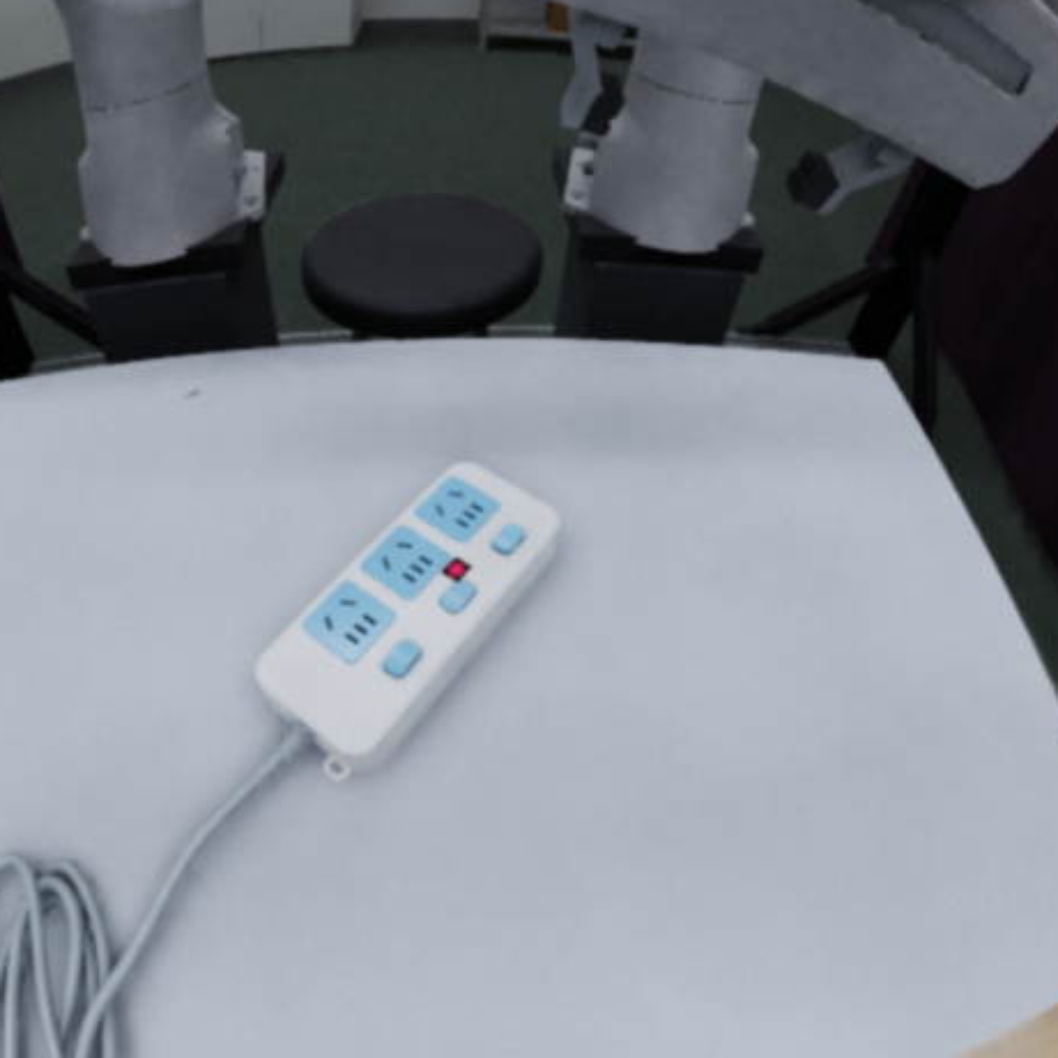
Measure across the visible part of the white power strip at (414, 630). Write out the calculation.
Actual span ≈ 7.5 cm
Edge pixels: (342, 571), (461, 669)
Span in the image = sqrt((461 - 342)^2 + (669 - 571)^2) = 154 px
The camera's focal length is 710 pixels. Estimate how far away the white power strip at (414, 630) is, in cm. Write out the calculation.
Depth = focal length * actual span / span in the image = 710 * 7.5 / 154 = 34.6 cm
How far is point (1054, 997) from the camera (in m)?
0.280
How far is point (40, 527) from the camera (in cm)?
34.0
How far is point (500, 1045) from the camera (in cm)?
24.5
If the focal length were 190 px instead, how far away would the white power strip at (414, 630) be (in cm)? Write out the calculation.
Depth = focal length * actual span / span in the image = 190 * 7.5 / 154 = 9.3 cm
